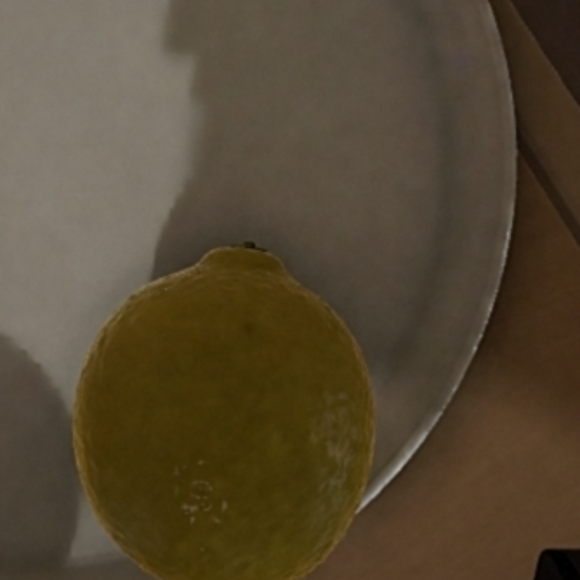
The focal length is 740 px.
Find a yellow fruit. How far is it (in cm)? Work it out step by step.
Location: (252, 461)
Edge pixels: (111, 314), (338, 541)
Apparent size = √((338 − 111)² + (541 − 314)²) = 321 px
Physical size ≈ 6.6 cm
Distance = focal length × physical size ÷ apparent size = 740 × 6.6 ÷ 321 = 15.2 cm
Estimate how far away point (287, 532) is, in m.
0.142
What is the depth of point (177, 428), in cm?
14.1
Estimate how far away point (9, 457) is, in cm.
21.0
